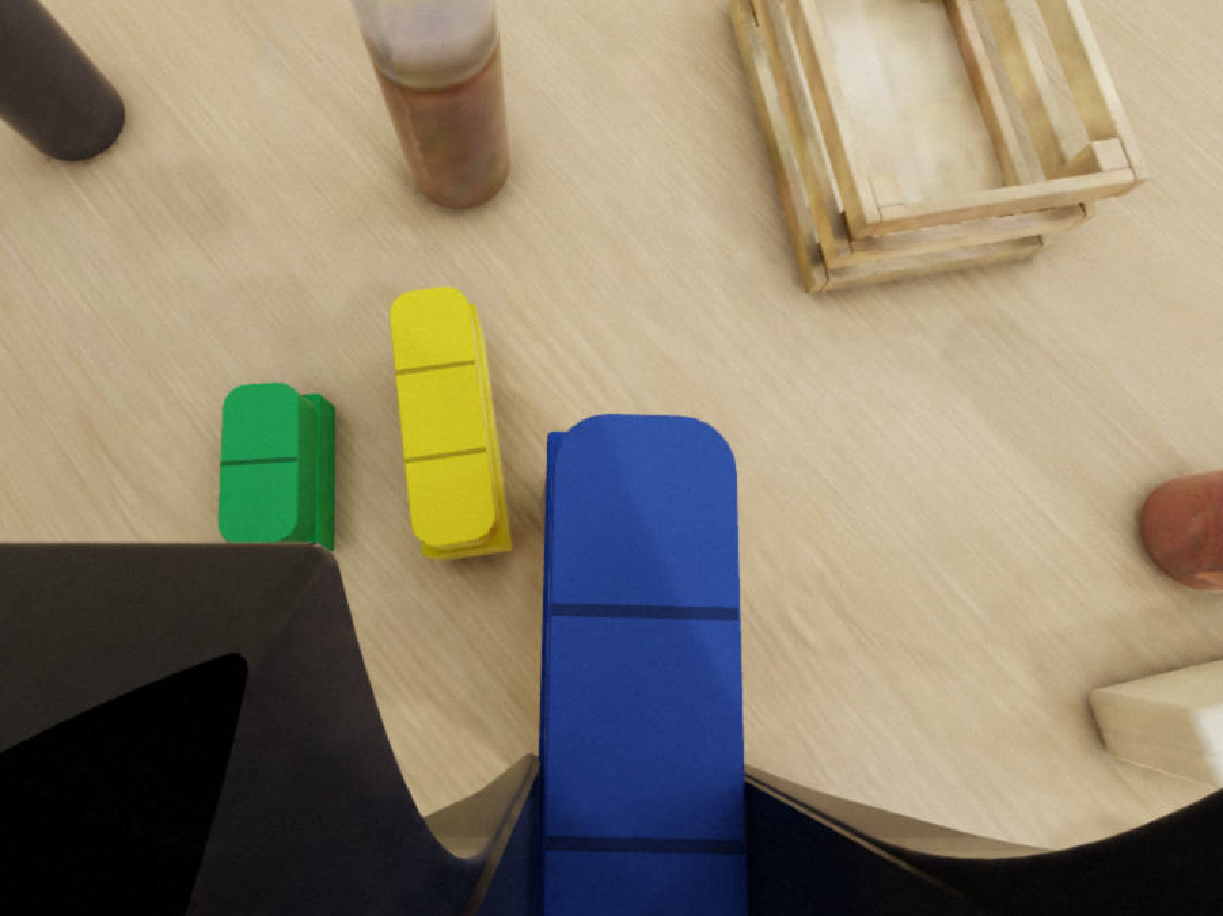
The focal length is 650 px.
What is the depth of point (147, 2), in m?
0.328
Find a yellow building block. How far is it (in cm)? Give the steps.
Location: (462, 467)
Endpoints: (428, 289), (464, 557)
Size in pixels = √((464 - 428)² + (557 - 289)²) = 270 px
Physical size ≈ 9.8 cm
Depth = focal length × physical size / size in pixels = 650 × 9.8 / 270 = 23.6 cm
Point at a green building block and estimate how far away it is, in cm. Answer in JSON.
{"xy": [293, 445], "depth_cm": 24.2}
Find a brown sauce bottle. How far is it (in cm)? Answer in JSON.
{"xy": [439, 53], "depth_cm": 21.5}
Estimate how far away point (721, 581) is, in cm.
9.8
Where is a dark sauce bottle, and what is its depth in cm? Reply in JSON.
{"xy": [68, 110], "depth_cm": 28.4}
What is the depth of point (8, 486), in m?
0.279
